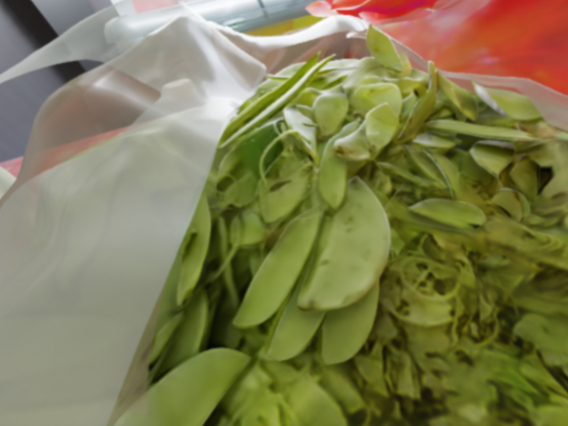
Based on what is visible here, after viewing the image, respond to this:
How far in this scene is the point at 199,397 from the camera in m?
0.096

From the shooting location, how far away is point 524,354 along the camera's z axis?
88 mm

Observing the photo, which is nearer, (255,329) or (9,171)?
(255,329)

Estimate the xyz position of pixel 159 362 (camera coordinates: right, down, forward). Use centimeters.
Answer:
(-5.3, 6.5, 10.9)

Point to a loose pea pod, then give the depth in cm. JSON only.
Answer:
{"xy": [260, 292], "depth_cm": 10.3}

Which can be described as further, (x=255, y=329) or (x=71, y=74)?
(x=71, y=74)

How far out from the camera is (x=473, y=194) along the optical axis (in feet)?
0.405

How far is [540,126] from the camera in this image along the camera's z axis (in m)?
0.124

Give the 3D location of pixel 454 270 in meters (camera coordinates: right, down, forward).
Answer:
(0.087, 0.029, 0.103)

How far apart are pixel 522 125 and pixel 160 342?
243mm

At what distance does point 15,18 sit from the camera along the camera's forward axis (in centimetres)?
110.2

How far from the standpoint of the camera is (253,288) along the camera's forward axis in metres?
0.107

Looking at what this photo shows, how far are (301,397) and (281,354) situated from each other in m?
0.025

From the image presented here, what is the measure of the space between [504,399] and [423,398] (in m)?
0.028

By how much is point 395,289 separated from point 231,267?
0.085 meters

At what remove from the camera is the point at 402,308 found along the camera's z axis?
0.339 feet

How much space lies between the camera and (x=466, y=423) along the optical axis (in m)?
0.078

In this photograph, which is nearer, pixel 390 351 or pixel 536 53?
pixel 390 351
